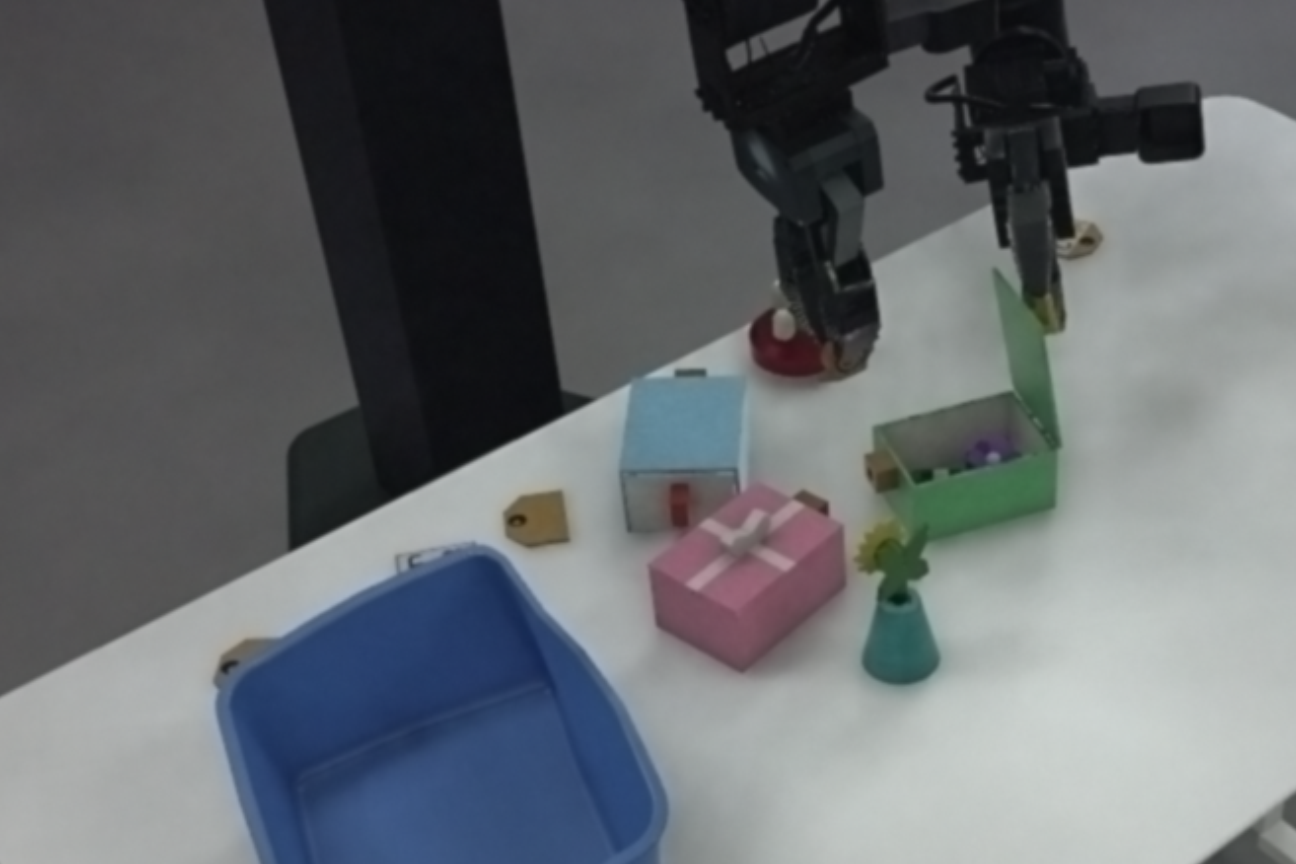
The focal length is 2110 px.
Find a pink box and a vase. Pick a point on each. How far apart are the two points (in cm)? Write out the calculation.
Pink box: at (695, 628), depth: about 132.5 cm
Vase: at (902, 632), depth: about 129.1 cm
Offset across the image: about 13.0 cm
Depth offset = 132.5 - 129.1 = 3.4 cm
Straight-line distance = sqrt(offset across the image^2 + depth offset^2) = sqrt(13.0^2 + 3.4^2) = 13.4 cm
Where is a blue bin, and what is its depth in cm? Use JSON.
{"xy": [389, 780], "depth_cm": 125.3}
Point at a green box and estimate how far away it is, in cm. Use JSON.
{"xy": [930, 448], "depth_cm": 145.3}
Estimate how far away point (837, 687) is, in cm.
131.0
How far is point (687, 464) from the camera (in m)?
1.392
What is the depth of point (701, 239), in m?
3.143
